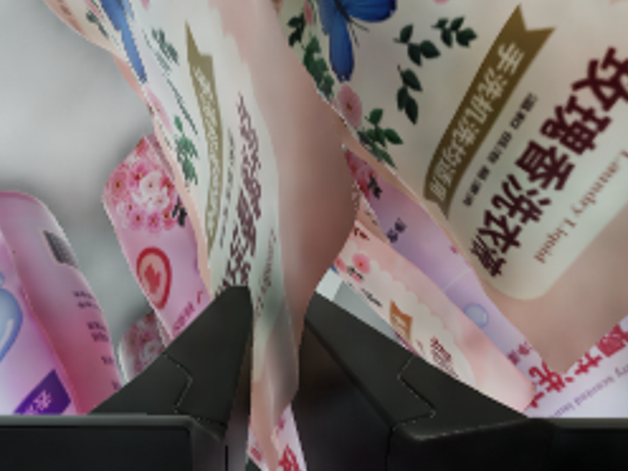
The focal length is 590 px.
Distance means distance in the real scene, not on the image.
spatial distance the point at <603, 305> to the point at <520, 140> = 0.04 m
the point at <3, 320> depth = 0.19 m
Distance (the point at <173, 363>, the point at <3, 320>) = 0.15 m
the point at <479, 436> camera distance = 0.05 m
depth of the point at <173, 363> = 0.07 m
